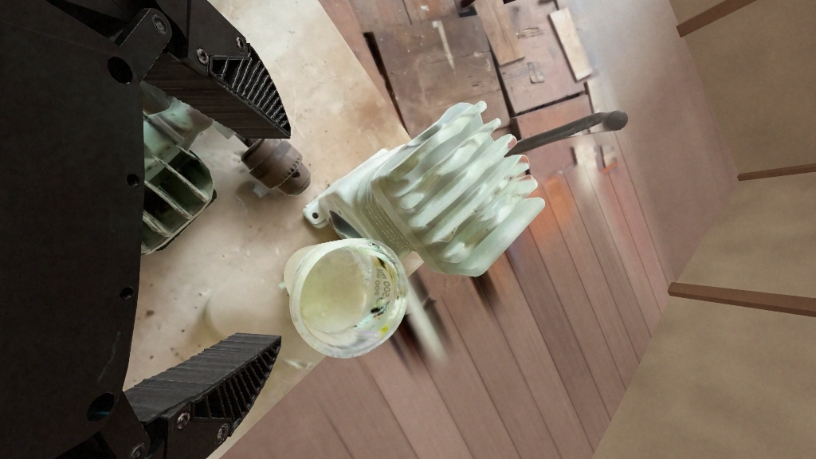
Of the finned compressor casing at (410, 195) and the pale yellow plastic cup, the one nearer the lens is the finned compressor casing.
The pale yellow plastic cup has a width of 4 inches.
